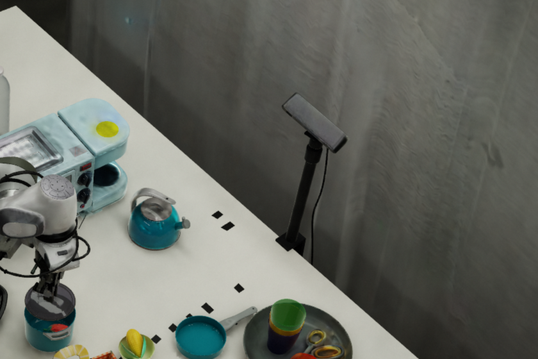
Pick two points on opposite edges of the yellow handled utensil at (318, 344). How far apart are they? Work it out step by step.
Physical span ~ 9.4 cm
Opposite edges: (306, 337), (341, 357)
Apparent span = sqrt((341 - 306)**2 + (357 - 337)**2) = 40 px
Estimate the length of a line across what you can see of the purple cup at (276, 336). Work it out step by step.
Physical span ~ 6.4 cm
Opposite edges: (267, 334), (295, 342)
Apparent span = sqrt((295 - 267)**2 + (342 - 334)**2) = 29 px
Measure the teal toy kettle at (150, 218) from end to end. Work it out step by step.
Physical span ~ 14.6 cm
Opposite edges: (130, 201), (177, 241)
Apparent span = sqrt((177 - 130)**2 + (241 - 201)**2) = 62 px
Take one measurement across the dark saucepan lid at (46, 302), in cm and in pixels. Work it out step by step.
Physical span ~ 11.1 cm
Opposite edges: (25, 305), (75, 299)
Apparent span = sqrt((75 - 25)**2 + (305 - 299)**2) = 50 px
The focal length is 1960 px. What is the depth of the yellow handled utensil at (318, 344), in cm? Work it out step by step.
Distance = focal length * physical span / apparent span = 1960 * 9.4 / 40 = 460.6 cm
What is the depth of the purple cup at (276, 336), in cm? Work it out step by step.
Distance = focal length * physical span / apparent span = 1960 * 6.4 / 29 = 432.6 cm
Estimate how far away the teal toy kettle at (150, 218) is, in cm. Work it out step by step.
Distance = focal length * physical span / apparent span = 1960 * 14.6 / 62 = 461.5 cm
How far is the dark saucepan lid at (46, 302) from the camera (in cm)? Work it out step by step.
Distance = focal length * physical span / apparent span = 1960 * 11.1 / 50 = 435.1 cm
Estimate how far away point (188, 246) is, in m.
4.576
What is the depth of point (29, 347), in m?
4.335
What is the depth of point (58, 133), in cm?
450.3
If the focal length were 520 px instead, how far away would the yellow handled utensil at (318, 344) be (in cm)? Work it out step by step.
Distance = focal length * physical span / apparent span = 520 * 9.4 / 40 = 122.2 cm
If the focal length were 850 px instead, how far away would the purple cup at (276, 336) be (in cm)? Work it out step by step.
Distance = focal length * physical span / apparent span = 850 * 6.4 / 29 = 187.6 cm
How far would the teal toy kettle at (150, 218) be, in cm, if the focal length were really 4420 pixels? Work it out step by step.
Distance = focal length * physical span / apparent span = 4420 * 14.6 / 62 = 1040.8 cm
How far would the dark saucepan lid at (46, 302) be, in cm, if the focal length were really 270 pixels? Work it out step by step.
Distance = focal length * physical span / apparent span = 270 * 11.1 / 50 = 59.9 cm
